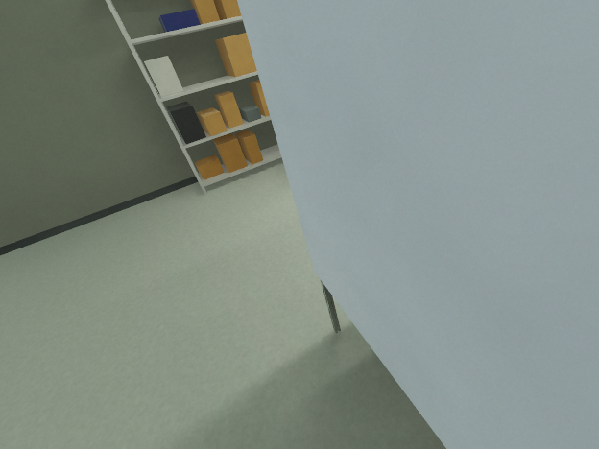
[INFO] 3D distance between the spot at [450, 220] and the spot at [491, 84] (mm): 146
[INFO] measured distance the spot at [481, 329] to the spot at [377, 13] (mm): 390
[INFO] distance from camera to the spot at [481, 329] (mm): 330
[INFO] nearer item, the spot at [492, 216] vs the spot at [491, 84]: spot at [491, 84]
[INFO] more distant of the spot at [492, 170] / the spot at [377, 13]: spot at [377, 13]
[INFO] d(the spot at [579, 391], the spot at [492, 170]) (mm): 230
